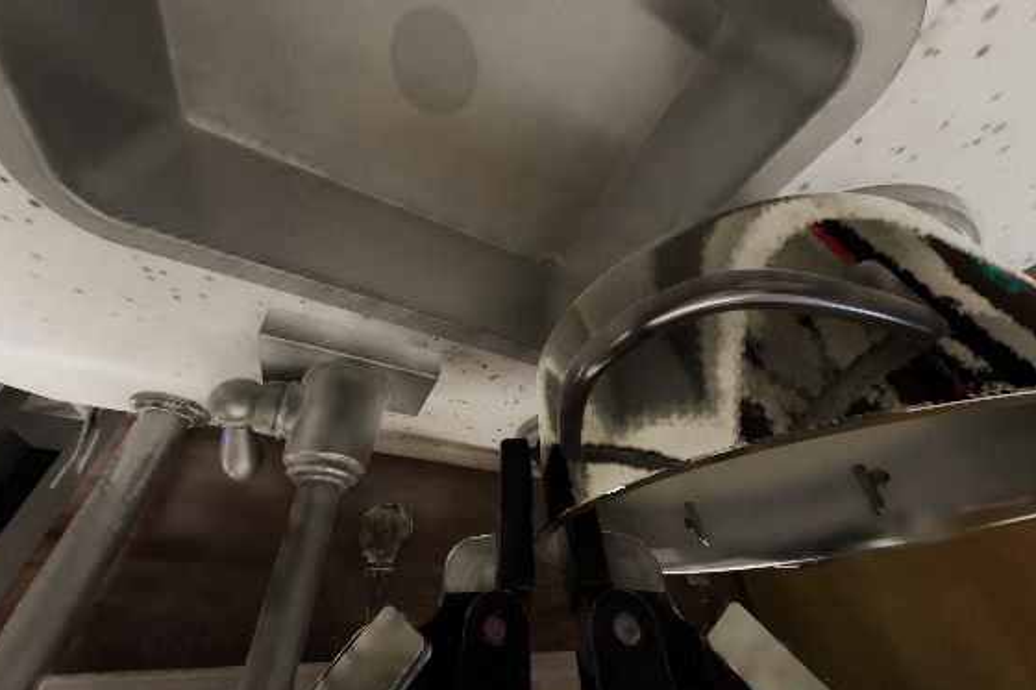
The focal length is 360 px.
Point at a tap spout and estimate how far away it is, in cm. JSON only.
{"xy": [296, 596], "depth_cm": 14.4}
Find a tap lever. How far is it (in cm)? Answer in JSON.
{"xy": [235, 406], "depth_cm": 16.9}
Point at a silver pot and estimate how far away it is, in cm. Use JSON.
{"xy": [726, 424], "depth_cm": 5.6}
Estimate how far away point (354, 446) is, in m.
0.174
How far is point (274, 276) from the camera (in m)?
0.165
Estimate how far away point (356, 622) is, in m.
0.258
